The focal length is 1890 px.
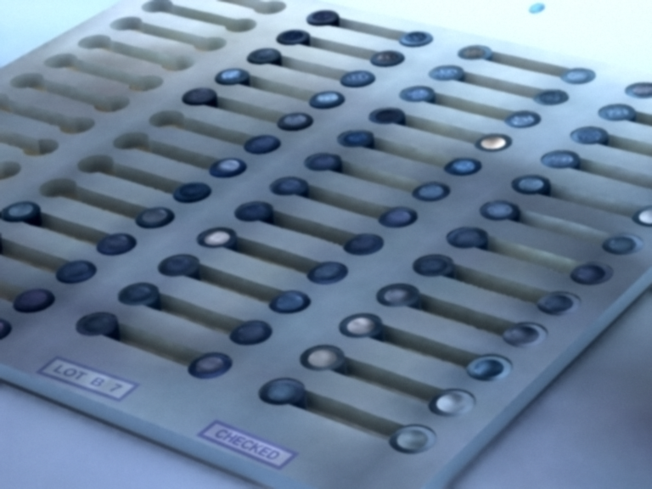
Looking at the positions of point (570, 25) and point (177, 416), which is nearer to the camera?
point (177, 416)

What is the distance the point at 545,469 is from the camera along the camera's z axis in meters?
0.41

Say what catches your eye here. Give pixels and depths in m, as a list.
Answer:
- small dark cylinder [26,212]: 0.522 m
- dark peg [30,300]: 0.482 m

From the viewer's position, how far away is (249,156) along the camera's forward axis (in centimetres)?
54.0

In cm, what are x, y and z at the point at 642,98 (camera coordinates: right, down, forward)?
(9.2, -4.2, 54.8)

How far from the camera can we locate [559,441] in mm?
424

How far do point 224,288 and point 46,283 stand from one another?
46 millimetres

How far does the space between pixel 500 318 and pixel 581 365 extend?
0.076ft

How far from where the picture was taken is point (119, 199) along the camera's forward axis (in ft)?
1.73

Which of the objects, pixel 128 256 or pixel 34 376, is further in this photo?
pixel 128 256

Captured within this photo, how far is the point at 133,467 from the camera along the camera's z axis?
1.411 ft

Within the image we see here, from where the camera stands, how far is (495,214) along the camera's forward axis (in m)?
0.50

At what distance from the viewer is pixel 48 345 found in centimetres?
46.5

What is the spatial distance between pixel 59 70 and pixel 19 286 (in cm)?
13.1

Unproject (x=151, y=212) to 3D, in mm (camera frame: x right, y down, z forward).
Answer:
(-48, -9, 516)

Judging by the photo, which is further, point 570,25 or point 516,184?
point 570,25

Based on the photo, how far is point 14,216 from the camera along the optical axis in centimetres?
52.2

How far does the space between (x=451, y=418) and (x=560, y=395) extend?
31 millimetres
